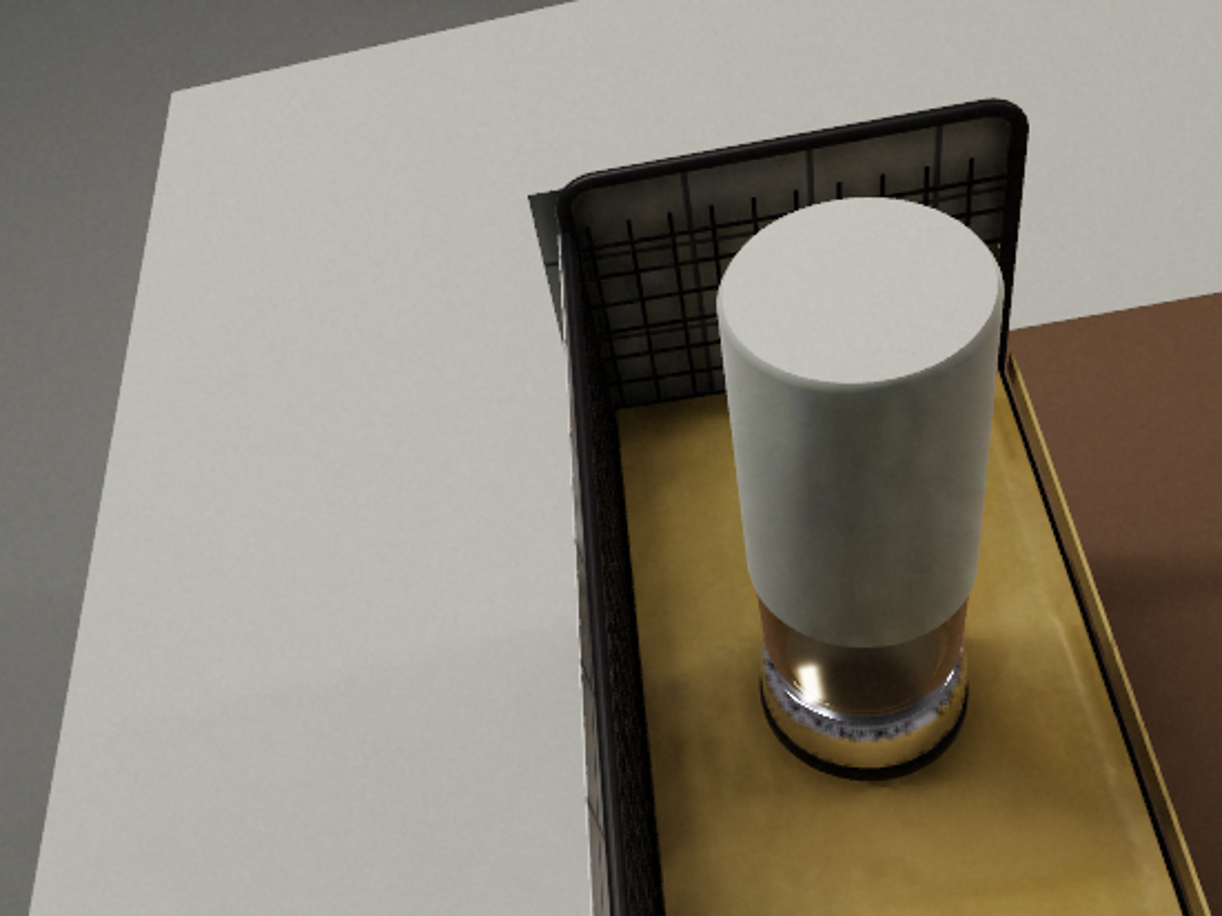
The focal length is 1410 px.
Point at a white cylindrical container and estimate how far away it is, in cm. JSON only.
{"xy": [901, 391], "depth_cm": 31.4}
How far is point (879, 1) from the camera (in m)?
0.956
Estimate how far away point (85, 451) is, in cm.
197.7
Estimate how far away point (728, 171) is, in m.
0.495
